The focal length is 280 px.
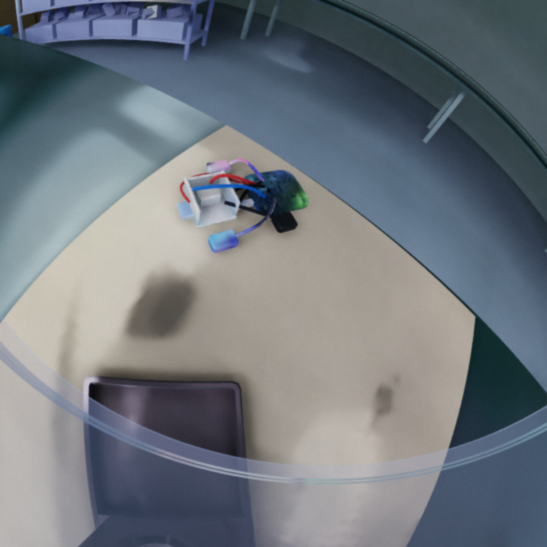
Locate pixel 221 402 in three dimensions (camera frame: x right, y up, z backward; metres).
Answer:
(-0.024, -0.060, -0.117)

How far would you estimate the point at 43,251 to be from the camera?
0.126 metres

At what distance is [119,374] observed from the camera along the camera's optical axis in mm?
110

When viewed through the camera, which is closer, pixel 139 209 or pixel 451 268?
pixel 139 209

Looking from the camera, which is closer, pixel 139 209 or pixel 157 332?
pixel 157 332

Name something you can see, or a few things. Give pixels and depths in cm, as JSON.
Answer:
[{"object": "assembly", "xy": [285, 198], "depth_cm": 18.4}]

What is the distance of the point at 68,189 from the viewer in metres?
0.147

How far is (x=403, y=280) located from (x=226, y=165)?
0.486 feet

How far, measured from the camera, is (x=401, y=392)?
14.6 centimetres

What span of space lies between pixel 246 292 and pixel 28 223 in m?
0.151

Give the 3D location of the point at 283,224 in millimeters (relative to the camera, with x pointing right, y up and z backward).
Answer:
(6, 30, -167)

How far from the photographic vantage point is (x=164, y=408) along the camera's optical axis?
109 millimetres

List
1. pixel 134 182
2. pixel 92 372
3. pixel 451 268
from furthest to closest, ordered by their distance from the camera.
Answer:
pixel 451 268, pixel 134 182, pixel 92 372

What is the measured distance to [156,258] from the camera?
5.56 inches

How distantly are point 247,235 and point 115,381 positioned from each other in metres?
0.108

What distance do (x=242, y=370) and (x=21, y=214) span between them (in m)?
0.177

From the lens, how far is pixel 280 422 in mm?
122

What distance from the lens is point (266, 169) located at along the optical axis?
7.65 inches
